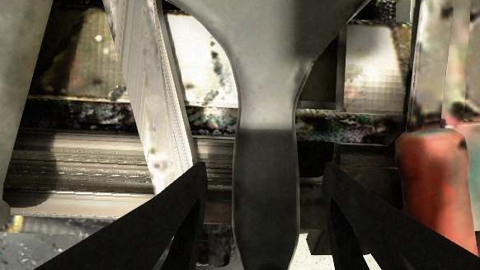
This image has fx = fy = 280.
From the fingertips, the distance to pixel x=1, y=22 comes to 0.112 m.
